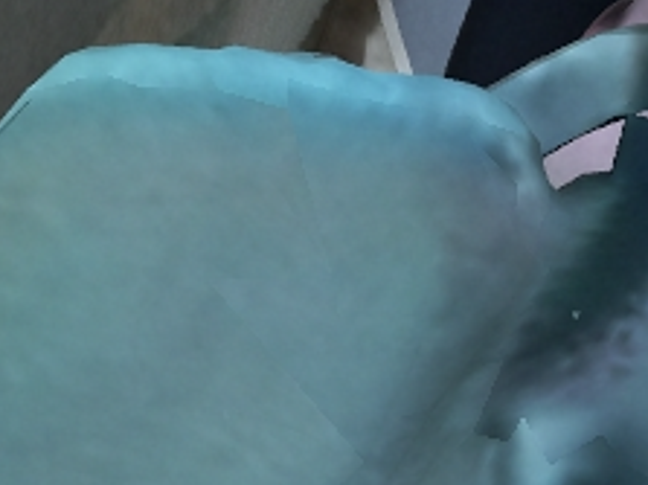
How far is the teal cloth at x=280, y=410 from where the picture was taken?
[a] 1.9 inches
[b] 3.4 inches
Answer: b
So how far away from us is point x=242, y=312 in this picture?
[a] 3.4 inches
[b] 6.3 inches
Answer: a
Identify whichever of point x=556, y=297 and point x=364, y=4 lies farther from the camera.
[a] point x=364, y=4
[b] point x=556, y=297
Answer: a
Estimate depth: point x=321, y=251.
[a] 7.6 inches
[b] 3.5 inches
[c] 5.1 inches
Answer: b
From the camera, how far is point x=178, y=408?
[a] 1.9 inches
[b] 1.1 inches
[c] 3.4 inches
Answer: c
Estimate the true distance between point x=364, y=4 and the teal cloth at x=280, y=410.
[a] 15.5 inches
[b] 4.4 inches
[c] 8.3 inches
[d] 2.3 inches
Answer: a
